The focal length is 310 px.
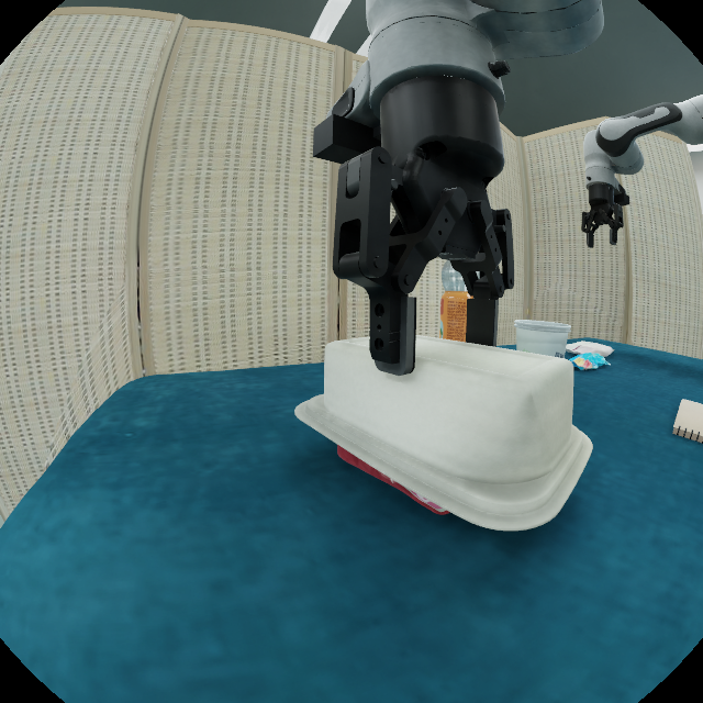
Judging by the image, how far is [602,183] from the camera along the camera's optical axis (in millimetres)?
532

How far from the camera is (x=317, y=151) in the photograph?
7.25 inches

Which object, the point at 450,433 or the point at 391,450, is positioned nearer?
the point at 450,433

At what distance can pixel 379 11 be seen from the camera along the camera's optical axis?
0.119 metres

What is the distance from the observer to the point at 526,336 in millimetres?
323

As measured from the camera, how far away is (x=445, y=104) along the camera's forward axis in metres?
0.119

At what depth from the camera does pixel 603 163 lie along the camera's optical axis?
1.687ft

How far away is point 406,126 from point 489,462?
165mm

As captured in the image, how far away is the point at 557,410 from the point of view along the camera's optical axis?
0.399 feet

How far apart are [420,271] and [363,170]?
0.173 feet

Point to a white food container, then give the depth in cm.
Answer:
(503,442), 10.9 cm

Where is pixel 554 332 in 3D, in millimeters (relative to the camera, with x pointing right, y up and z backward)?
(226, 21, -298)

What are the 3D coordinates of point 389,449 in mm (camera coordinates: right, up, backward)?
(19, -49, -149)

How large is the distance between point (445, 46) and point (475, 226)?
111 mm

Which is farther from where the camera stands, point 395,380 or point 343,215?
point 395,380

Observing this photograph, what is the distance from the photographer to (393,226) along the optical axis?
15.8cm

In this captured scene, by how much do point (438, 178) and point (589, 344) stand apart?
0.734m
